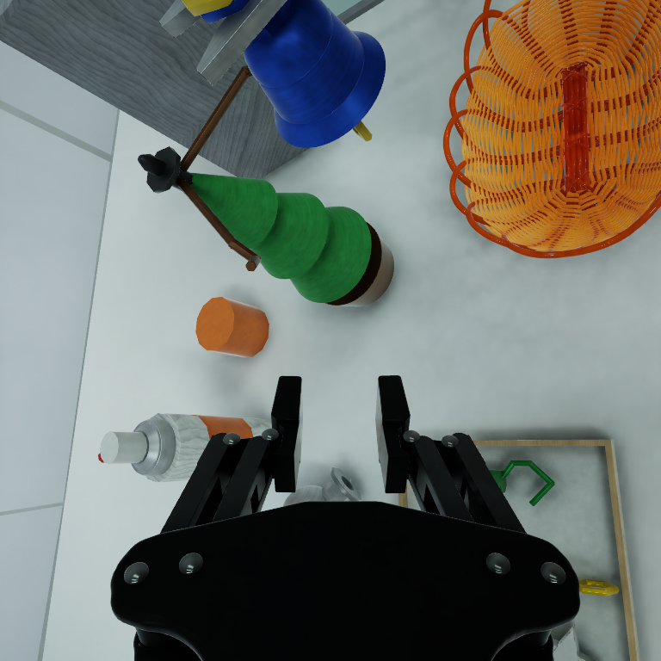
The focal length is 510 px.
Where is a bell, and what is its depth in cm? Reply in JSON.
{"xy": [331, 89], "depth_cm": 14.8}
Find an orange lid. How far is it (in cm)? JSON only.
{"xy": [242, 337], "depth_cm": 39.4}
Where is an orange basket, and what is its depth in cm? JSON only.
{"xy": [563, 235], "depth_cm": 27.9}
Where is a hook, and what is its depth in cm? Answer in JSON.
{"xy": [500, 474], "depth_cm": 27.9}
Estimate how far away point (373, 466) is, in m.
0.341
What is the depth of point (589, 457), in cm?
26.4
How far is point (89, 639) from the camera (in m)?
0.479
